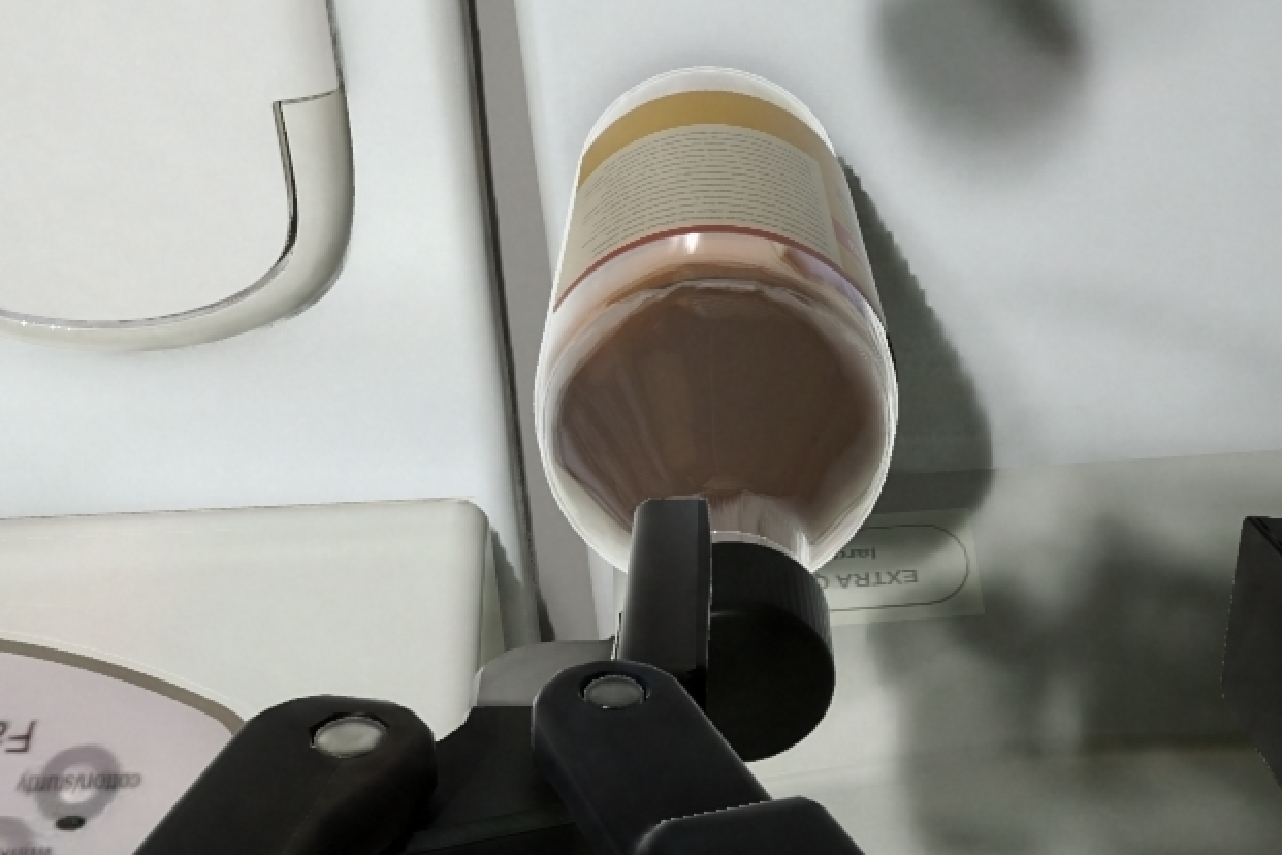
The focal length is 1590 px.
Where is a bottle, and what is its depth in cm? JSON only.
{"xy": [651, 354], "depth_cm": 25.8}
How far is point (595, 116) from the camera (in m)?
0.379
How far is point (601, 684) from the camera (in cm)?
11.7
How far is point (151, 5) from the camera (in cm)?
34.4
